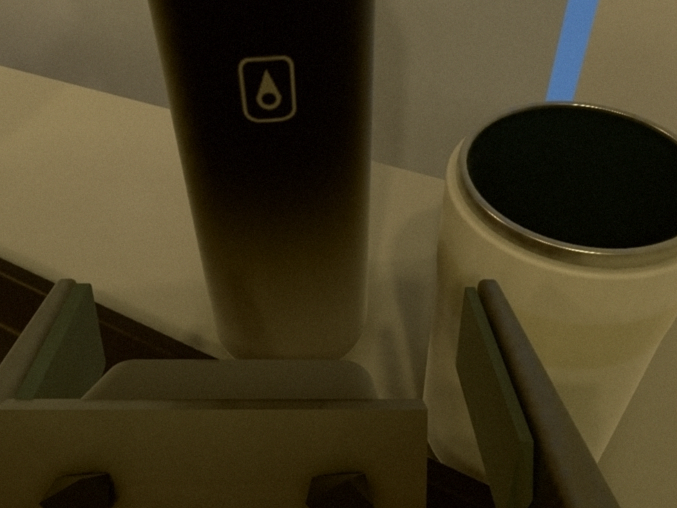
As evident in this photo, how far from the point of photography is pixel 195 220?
270 mm

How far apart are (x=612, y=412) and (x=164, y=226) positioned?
25.1 centimetres

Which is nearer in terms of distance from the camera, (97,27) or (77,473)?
(77,473)

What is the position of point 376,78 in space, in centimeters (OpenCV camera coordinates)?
(2.7, -12.7, 50.6)

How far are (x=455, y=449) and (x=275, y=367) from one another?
0.222 metres

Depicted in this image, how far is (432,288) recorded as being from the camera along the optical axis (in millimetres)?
353

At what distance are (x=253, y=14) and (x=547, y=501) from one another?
144 millimetres

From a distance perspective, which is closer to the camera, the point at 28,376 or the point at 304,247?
the point at 28,376

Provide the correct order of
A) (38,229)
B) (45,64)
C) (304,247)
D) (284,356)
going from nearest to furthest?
(304,247) → (284,356) → (38,229) → (45,64)

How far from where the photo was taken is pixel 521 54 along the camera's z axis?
45.5 centimetres

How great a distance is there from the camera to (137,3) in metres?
0.539

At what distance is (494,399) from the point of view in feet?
0.399

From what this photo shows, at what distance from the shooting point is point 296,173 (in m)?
0.232

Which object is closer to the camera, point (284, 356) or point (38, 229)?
point (284, 356)

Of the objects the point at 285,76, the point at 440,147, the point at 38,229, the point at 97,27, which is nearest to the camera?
the point at 285,76

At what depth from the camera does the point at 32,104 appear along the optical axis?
47.9 centimetres

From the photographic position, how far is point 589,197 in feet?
0.778

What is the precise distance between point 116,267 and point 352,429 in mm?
342

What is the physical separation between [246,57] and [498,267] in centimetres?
9.3

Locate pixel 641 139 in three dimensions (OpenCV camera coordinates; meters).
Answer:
(0.093, -0.035, 0.220)

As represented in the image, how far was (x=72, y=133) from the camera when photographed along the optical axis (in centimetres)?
45.3

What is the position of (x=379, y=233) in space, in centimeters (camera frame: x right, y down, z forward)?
(2.2, -1.1, 38.2)

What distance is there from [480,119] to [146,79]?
286 mm
